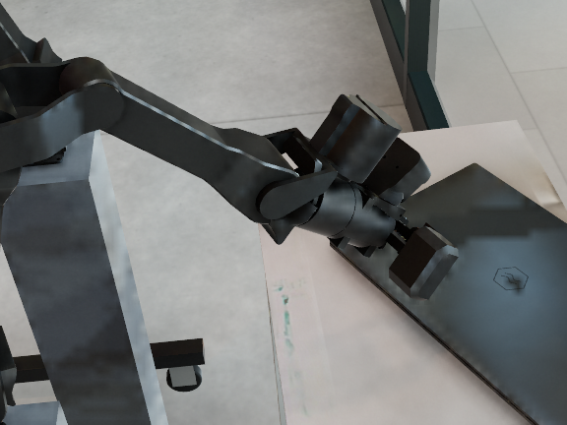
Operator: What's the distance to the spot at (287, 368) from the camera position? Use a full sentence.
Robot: The image puts the spot at (287, 368) at a depth of 3.3 feet.
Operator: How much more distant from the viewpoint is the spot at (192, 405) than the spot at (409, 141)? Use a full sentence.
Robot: The distance from the camera to the spot at (192, 405) exceeds that to the spot at (409, 141) by 1.9 feet.
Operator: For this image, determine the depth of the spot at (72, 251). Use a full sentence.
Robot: Looking through the camera, the spot at (72, 251) is about 4.1 feet away.
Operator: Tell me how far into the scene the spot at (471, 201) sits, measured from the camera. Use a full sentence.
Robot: From the lens, the spot at (471, 201) is about 3.8 feet away.
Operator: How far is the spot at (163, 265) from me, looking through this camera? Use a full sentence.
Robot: Along the camera's viewing axis, the spot at (163, 265) is 7.3 feet out.
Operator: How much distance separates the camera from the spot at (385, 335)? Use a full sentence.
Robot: In this image, the depth of the spot at (385, 335) is roughly 3.4 feet.
